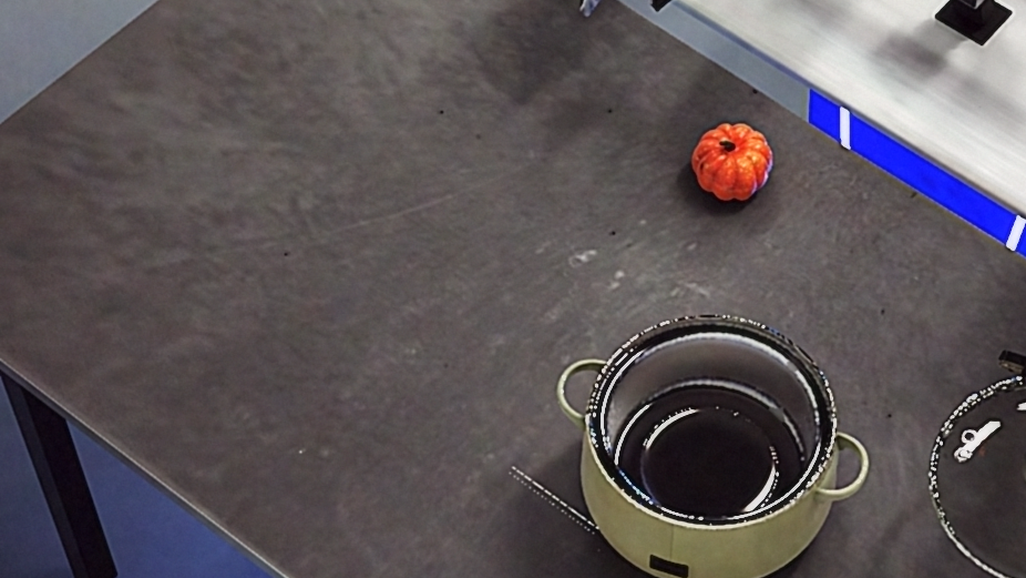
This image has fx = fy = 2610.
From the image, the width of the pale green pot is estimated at twenty-six centimetres.
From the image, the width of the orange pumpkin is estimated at eight centimetres.
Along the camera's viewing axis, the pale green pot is two hundred fifty-four centimetres out.
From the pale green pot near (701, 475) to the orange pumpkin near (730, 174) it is thirty-seven centimetres.
